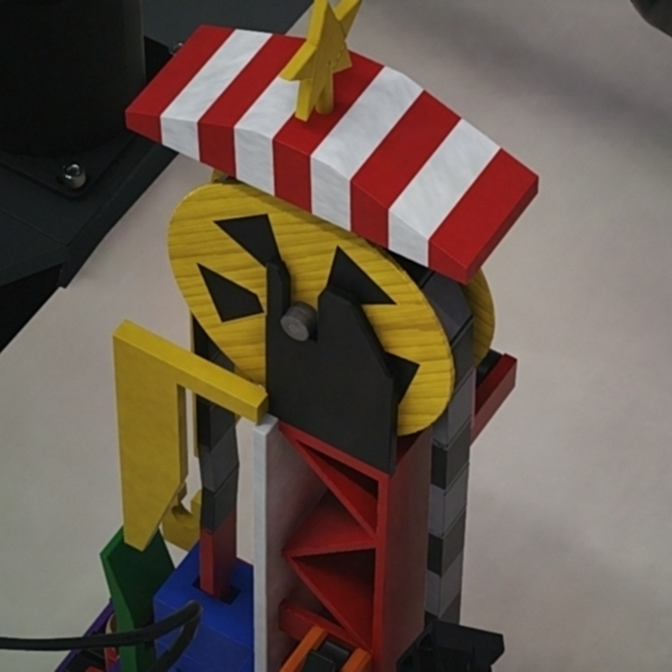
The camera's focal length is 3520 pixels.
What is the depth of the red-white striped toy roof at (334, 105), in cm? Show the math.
Physical size: about 9.3 cm
Edges: (189, 38), (533, 198)
Size in pixels = sqrt((533 - 189)^2 + (198 - 38)^2) = 379 px
Depth = focal length * physical size / size in pixels = 3520 * 9.3 / 379 = 86.4 cm
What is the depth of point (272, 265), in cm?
82.6
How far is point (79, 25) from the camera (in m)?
1.24
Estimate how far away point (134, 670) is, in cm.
101.3
